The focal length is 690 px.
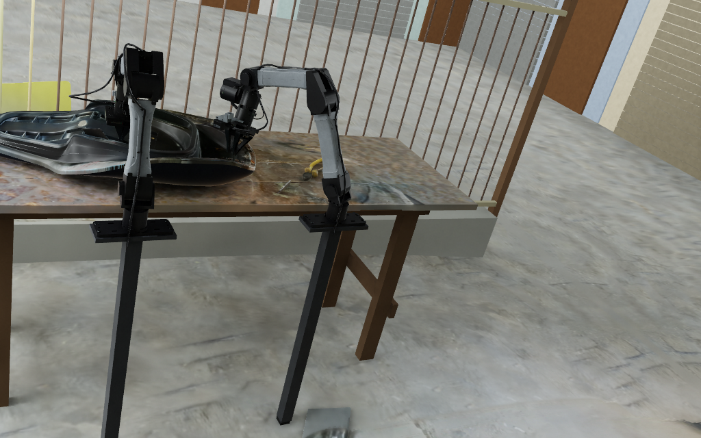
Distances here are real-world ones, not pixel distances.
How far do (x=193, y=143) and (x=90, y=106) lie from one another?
14.72 inches

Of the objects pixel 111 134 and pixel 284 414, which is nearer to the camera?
pixel 111 134

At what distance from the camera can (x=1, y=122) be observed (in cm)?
208.0

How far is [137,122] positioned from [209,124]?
571mm

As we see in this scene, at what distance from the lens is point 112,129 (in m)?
2.137

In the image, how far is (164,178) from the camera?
203.9 cm

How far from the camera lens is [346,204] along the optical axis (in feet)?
6.978

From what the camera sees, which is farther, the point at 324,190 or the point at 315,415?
the point at 315,415

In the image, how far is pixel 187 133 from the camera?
2.226 metres

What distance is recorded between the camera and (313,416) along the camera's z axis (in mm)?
2548

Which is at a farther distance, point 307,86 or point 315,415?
point 315,415

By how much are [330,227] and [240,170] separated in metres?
0.330

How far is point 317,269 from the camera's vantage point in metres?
2.218

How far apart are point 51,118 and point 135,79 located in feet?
2.055

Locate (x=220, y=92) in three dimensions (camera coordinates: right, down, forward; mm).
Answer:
(-410, -399, 2173)

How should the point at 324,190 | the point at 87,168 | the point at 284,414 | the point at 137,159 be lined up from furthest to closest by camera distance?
the point at 284,414, the point at 324,190, the point at 87,168, the point at 137,159

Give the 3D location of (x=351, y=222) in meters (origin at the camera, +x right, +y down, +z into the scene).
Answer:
(0.003, 0.012, 2.154)

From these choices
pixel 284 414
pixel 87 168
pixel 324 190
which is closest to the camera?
pixel 87 168

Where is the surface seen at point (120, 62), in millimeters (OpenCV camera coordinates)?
(-637, -434, 1908)

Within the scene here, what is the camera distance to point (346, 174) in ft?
6.898

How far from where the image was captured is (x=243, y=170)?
2.143 meters

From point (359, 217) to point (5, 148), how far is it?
41.95 inches

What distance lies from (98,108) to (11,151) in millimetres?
322
